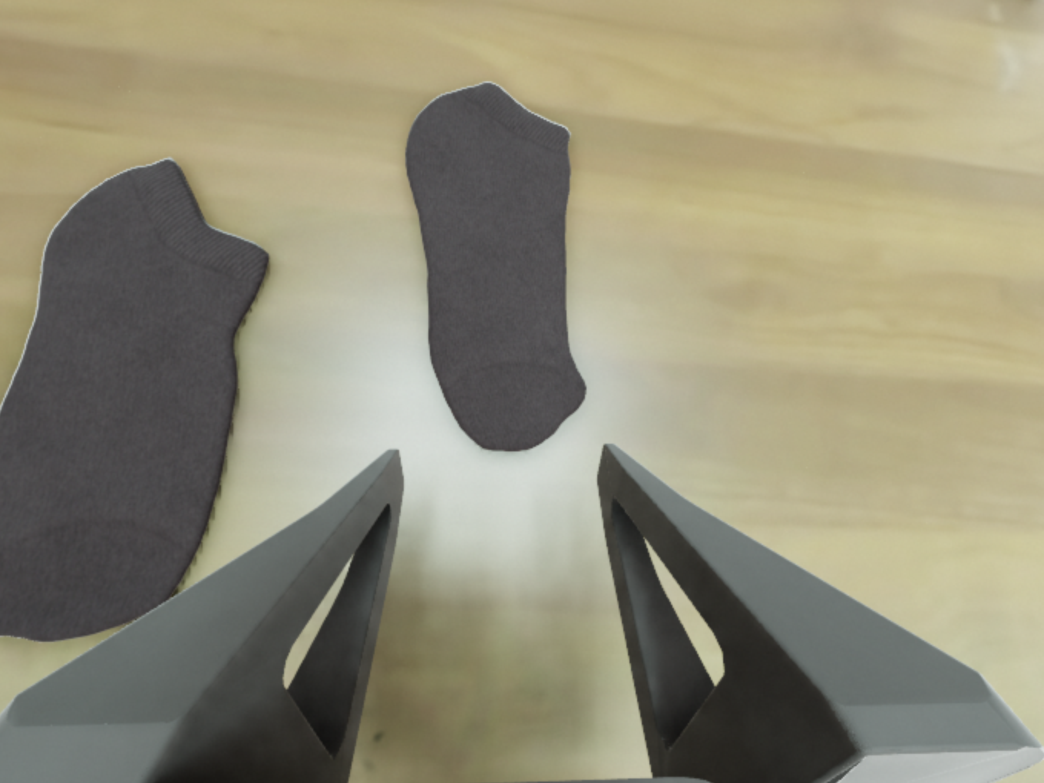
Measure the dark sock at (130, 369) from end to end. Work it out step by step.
Actual size ≈ 18.8 cm
Edge pixels: (48, 641), (188, 182)
Size in pixels = √((188 - 48)² + (641 - 182)²) = 480 px
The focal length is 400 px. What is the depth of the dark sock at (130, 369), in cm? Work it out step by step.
Depth = focal length × actual size / size in pixels = 400 × 18.8 / 480 = 15.7 cm
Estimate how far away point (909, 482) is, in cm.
19.9
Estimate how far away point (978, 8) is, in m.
0.29
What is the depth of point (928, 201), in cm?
24.4
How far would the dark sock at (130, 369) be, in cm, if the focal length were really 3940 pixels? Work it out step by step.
Depth = focal length × actual size / size in pixels = 3940 × 18.8 / 480 = 154.3 cm
